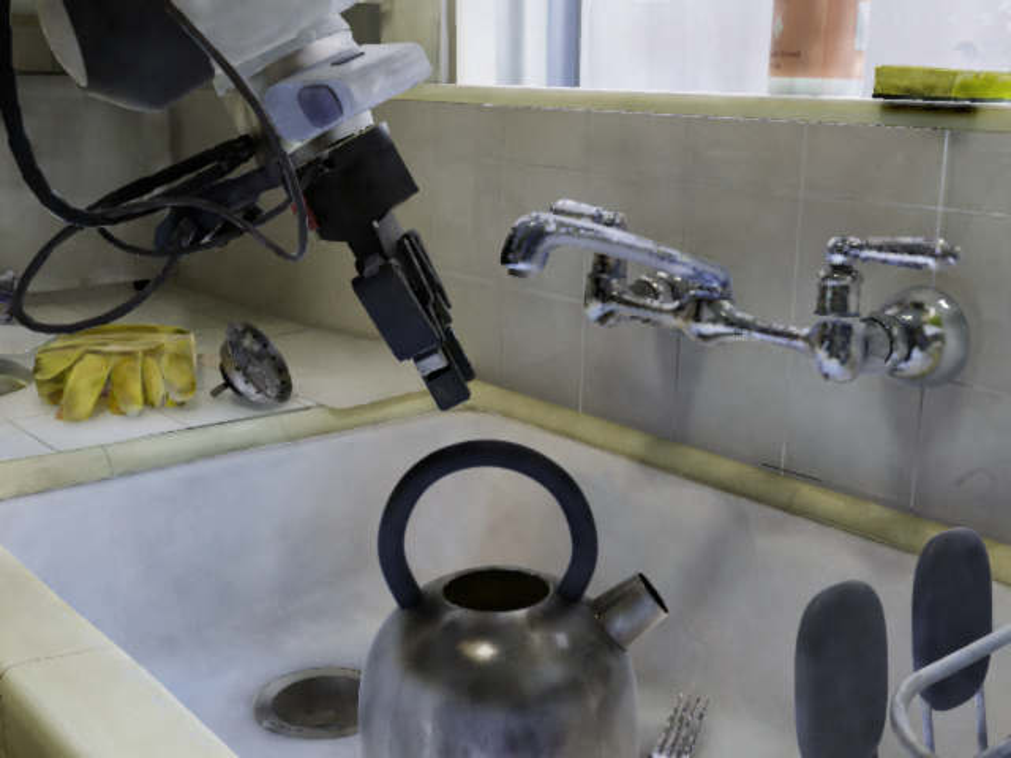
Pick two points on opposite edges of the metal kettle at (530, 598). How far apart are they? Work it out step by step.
True span ≈ 18.1 cm
Edge pixels: (393, 598), (661, 598)
Span in the image = 661 - 393 = 268 px
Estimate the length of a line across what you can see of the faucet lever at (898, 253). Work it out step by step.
True span ≈ 8.2 cm
Edge pixels: (824, 250), (963, 256)
Span in the image = sqrt((963 - 824)^2 + (256 - 250)^2) = 139 px
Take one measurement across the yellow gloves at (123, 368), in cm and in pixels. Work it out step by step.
True span ≈ 13.8 cm
Edge pixels: (34, 380), (195, 360)
Span in the image = sqrt((195 - 34)^2 + (380 - 360)^2) = 162 px
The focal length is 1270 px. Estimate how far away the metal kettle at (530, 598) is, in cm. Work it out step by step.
Depth = focal length * true span / span in the image = 1270 * 18.1 / 268 = 85.8 cm
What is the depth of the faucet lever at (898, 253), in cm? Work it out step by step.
Depth = focal length * true span / span in the image = 1270 * 8.2 / 139 = 74.9 cm
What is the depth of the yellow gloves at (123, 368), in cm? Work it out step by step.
Depth = focal length * true span / span in the image = 1270 * 13.8 / 162 = 108.2 cm
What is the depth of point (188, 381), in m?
1.084
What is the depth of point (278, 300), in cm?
146.8
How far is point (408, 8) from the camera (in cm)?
123.2
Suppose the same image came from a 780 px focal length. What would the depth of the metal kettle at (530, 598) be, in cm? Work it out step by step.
Depth = focal length * true span / span in the image = 780 * 18.1 / 268 = 52.7 cm
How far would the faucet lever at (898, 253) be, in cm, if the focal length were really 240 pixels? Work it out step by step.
Depth = focal length * true span / span in the image = 240 * 8.2 / 139 = 14.2 cm
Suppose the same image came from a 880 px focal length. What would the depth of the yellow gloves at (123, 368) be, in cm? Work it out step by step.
Depth = focal length * true span / span in the image = 880 * 13.8 / 162 = 75.0 cm
